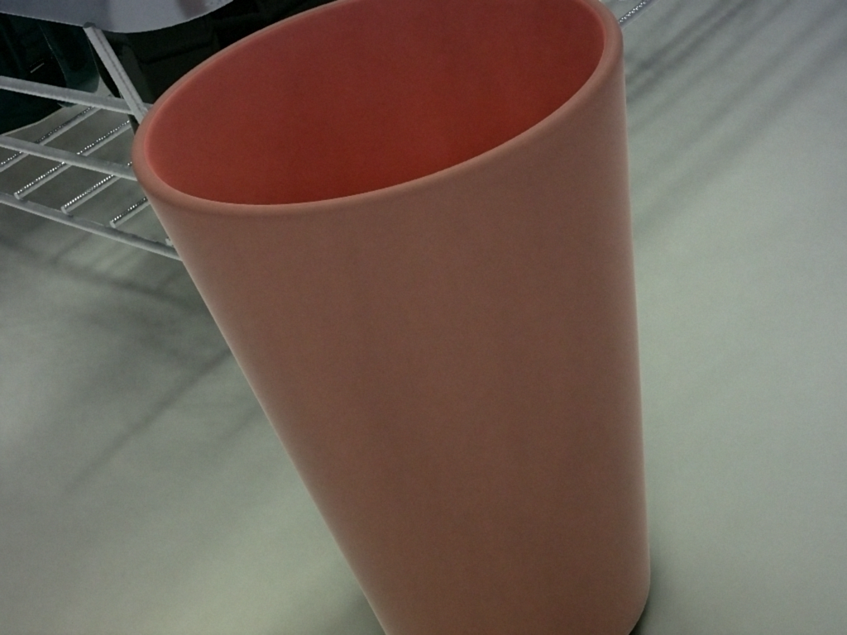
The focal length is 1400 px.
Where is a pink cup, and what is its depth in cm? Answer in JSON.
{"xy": [405, 145], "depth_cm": 29.4}
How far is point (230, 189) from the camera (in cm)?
27.5
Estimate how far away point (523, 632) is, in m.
0.276
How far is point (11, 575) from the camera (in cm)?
36.3
